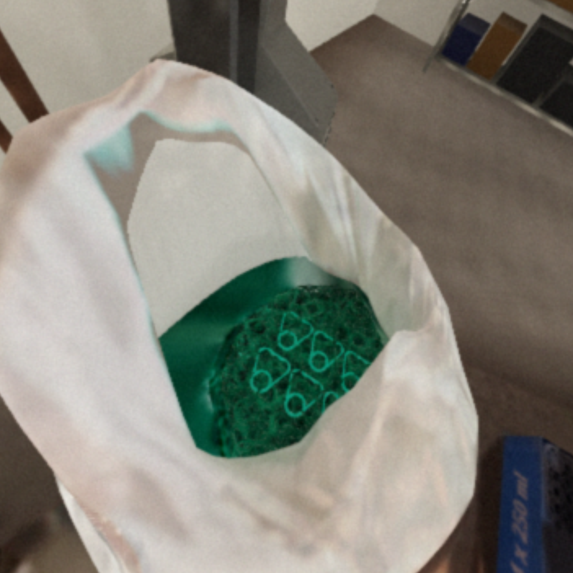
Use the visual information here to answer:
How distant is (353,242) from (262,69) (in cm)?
51.6

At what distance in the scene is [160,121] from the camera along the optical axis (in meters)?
0.249

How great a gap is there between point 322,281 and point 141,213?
1.303ft

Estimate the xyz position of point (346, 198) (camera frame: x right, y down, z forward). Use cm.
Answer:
(9.3, -13.3, 41.1)

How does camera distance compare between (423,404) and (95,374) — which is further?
(423,404)

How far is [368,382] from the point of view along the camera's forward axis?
14.00 inches

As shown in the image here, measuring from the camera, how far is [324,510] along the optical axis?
0.335 metres

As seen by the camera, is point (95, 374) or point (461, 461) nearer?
point (95, 374)

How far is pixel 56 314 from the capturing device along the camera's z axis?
207 mm

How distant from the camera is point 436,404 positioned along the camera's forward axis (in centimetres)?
37.6

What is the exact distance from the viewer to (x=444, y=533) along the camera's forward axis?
18.02 inches

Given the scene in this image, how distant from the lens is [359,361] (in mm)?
544

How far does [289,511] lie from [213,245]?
12.70 inches

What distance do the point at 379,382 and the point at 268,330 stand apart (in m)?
0.238

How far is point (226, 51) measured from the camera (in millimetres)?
485

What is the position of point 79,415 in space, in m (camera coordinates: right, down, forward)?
(-0.124, 0.074, 0.221)

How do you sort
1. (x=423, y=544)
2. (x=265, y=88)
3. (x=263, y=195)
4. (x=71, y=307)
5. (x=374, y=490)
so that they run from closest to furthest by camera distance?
(x=71, y=307) < (x=374, y=490) < (x=263, y=195) < (x=423, y=544) < (x=265, y=88)
